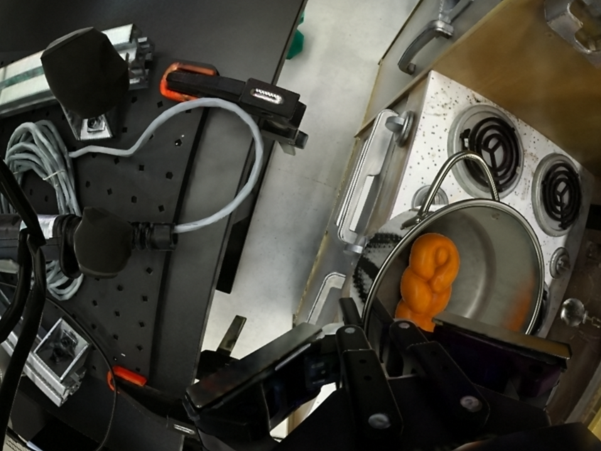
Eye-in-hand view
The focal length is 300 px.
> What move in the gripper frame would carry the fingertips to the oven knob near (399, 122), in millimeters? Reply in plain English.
It's 103 millimetres right, 155 millimetres up and 243 millimetres forward.
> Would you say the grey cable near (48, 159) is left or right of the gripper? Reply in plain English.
Left, as far as I can tell.
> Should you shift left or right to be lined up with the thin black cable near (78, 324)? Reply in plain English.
Pretty sure it's left.
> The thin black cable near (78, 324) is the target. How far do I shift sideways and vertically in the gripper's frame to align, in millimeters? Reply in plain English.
In the gripper's own frame, pointing the fingers straight at the thin black cable near (78, 324) calls for a shift of 229 millimetres left and 47 millimetres down.
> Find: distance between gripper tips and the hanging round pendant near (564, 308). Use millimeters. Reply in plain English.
Around 412 millimetres, I'd say.
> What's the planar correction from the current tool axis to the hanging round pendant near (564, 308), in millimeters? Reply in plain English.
Aligning the claw with the hanging round pendant near (564, 308) in the gripper frame takes 372 millimetres right and 100 millimetres down.
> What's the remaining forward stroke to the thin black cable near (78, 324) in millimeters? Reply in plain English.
The thin black cable near (78, 324): 37 millimetres.
